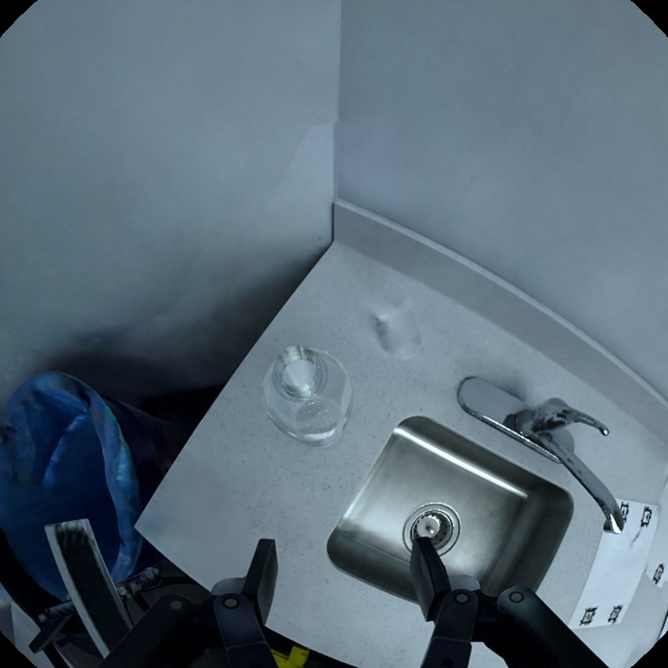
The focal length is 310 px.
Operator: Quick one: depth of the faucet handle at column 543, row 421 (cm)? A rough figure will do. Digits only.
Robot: 35
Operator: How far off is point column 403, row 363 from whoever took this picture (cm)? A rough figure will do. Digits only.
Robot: 47
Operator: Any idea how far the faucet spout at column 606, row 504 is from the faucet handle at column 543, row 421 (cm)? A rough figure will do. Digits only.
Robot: 16
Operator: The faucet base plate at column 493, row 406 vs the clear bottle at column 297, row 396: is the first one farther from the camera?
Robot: yes
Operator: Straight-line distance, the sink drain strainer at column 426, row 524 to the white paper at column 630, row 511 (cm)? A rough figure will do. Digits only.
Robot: 45
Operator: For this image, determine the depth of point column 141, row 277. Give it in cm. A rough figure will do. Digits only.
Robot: 50
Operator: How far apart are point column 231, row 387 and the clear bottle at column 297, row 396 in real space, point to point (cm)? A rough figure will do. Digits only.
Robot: 31
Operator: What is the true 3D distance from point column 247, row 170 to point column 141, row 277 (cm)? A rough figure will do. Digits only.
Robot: 30
